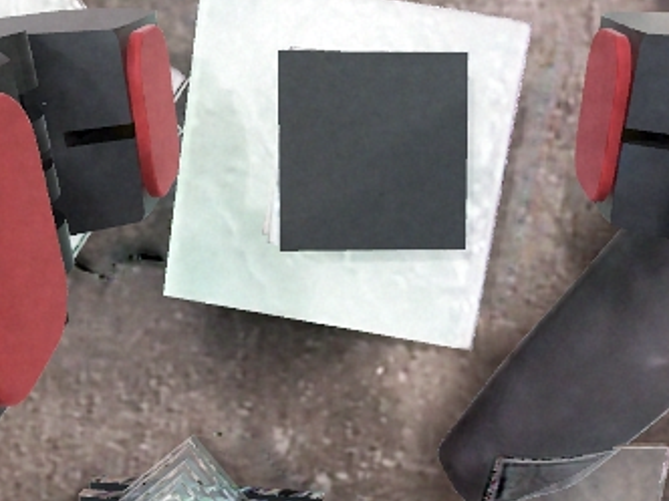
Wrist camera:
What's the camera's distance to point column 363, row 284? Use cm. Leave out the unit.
18.4
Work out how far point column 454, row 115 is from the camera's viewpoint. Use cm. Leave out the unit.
15.9
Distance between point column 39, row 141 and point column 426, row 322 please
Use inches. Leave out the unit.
4.3
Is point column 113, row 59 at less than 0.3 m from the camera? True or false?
True
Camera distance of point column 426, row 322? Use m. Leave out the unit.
0.182
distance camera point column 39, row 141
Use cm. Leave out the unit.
11.2
